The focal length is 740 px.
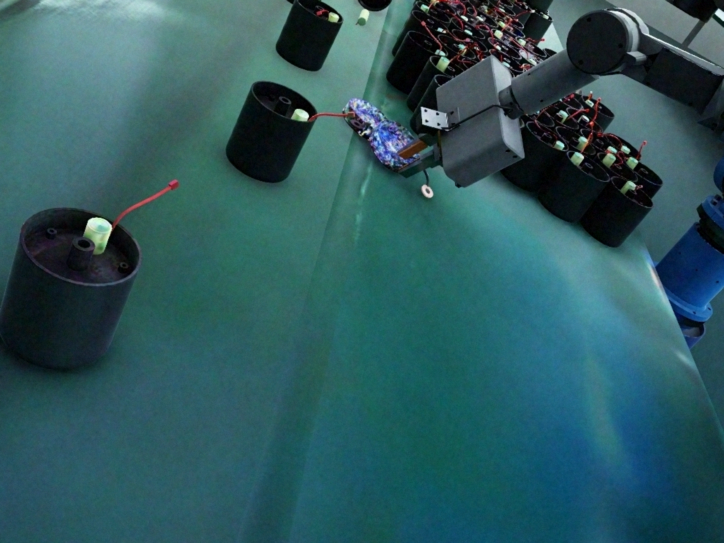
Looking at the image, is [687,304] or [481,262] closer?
[481,262]

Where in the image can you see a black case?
(622,201)

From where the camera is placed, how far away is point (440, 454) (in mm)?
611

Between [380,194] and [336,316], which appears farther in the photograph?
[380,194]

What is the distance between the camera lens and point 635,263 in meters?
1.13

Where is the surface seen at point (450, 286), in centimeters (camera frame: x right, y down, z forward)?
(9.7, 1.7, 82.3)

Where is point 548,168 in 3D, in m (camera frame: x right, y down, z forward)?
(0.281, -0.155, 1.120)

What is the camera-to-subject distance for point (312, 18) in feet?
3.40

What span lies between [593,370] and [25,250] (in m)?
0.61

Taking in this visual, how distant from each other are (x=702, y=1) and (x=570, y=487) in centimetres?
100.7

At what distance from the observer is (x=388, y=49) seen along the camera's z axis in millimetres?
1365

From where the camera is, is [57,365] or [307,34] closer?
[57,365]

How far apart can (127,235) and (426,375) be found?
30.7 centimetres

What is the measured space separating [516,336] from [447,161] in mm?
221

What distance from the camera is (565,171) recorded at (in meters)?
1.09

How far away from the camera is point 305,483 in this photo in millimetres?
526

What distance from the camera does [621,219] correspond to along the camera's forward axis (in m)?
1.09

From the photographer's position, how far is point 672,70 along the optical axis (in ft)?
2.37
